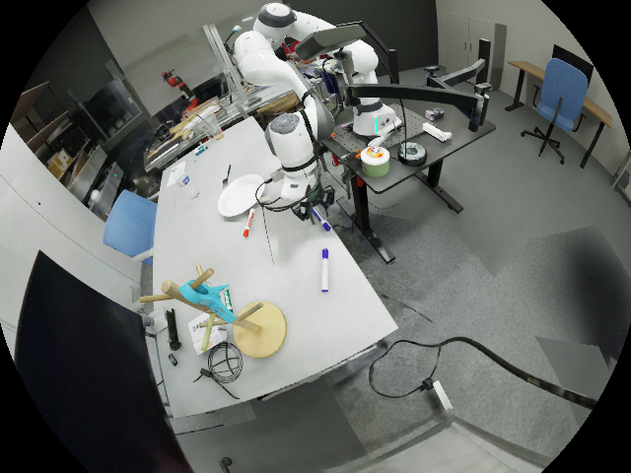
In this photo, of the white plate seen at [239, 203] and the wooden stand seen at [263, 338], the more distant one is the white plate.
In this photo, of the blue clip seen at [198, 295] and the plastic cup seen at [211, 121], the more distant one is the plastic cup.
In this photo, of point [98, 310] and point [420, 463], the more distant one is point [420, 463].
In this photo, of point [277, 92] and point [247, 66], the more distant one is point [277, 92].
In this photo, of point [102, 342] and point [283, 324], the more distant one is point [283, 324].
Measured from the camera, point [229, 348] is 56.6 cm away.
Taking depth into account, the blue clip seen at [198, 295] and the wooden stand seen at [263, 338] are 29.5 cm apart.
